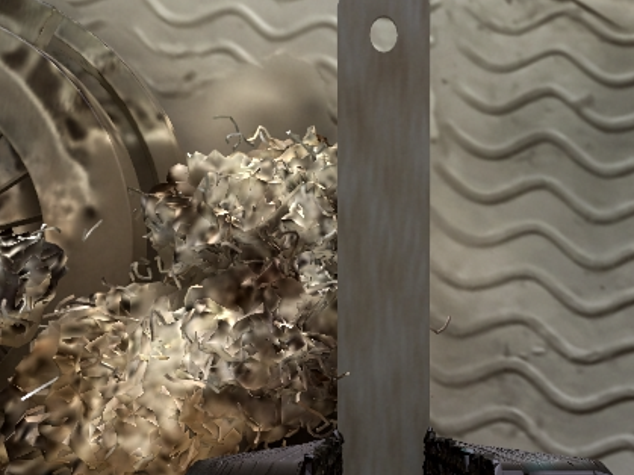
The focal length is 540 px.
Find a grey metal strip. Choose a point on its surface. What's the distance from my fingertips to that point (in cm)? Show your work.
Where the fingertips would meet: pixel (383, 459), depth ≈ 15.9 cm
Grey metal strip: pixel (382, 123), depth ≈ 15.5 cm
Forward = object depth - fingertip depth = 15.5 - 15.9 = -0.4 cm
Right of the fingertips ≈ -0.1 cm
Down from the fingertips ≈ -9.9 cm
Total distance = sqrt(forward^2 + right^2 + down^2) = sqrt((-0.4)^2 + (-0.1)^2 + (-9.9)^2) = 9.9 cm
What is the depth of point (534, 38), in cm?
23.2
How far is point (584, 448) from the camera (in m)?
0.209
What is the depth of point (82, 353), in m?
0.140
